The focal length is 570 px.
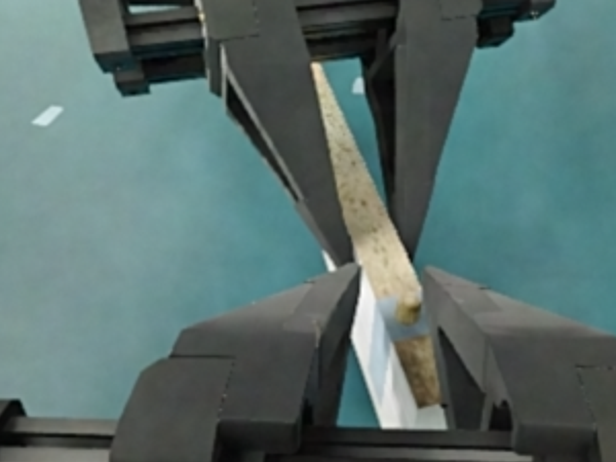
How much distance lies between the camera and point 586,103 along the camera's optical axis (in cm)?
36.1

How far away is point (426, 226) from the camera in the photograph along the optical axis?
0.937ft

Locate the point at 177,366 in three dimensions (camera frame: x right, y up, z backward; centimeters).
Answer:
(-2.0, -2.2, -9.3)

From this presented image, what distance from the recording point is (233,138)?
0.344m

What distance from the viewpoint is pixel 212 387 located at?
0.288 ft

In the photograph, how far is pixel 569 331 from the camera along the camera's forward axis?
0.322 ft

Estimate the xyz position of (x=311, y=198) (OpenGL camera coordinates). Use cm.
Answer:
(0.3, 0.9, -19.0)

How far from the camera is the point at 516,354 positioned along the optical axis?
3.57 inches

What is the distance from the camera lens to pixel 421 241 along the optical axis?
0.914 ft

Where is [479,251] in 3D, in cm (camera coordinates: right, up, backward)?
(8.5, -1.2, -27.2)

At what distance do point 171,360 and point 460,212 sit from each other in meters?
0.225

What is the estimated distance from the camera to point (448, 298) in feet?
0.427

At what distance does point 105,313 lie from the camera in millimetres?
255
